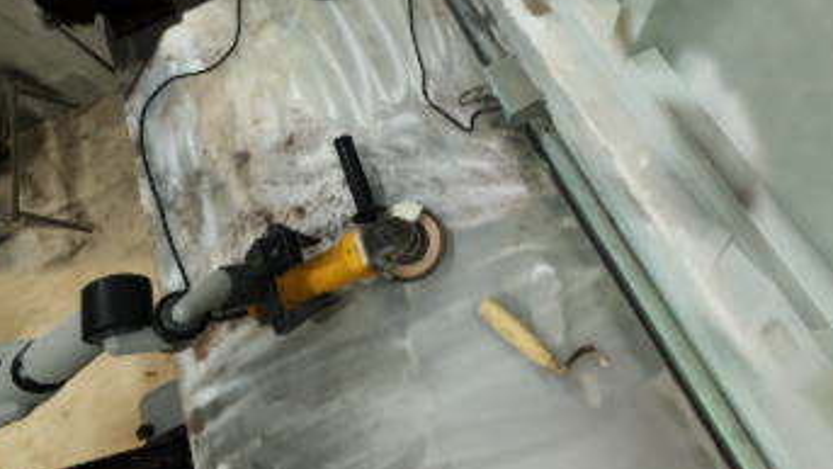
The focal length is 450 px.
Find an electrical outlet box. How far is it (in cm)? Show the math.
Position in the image: (518, 83)
Edge pixels: (490, 64), (525, 123)
Span in pixels = sqrt((525 - 490)^2 + (123 - 64)^2) = 69 px
True span: about 10.9 cm
Depth = focal length * true span / span in pixels = 450 * 10.9 / 69 = 71.1 cm
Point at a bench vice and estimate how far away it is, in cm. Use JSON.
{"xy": [144, 6], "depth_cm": 95.3}
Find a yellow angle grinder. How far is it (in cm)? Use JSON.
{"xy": [360, 253], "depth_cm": 64.0}
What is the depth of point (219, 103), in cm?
87.8
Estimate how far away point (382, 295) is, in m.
0.709
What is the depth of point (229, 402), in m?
0.679
